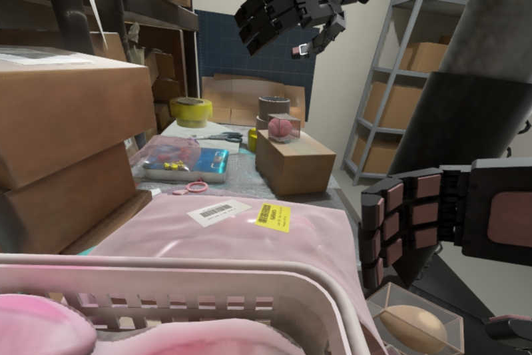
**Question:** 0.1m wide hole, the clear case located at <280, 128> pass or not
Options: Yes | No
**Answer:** Yes

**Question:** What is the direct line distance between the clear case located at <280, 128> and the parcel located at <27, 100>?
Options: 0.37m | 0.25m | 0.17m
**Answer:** 0.37m

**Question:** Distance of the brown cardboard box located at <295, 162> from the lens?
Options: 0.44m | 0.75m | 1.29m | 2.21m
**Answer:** 0.44m

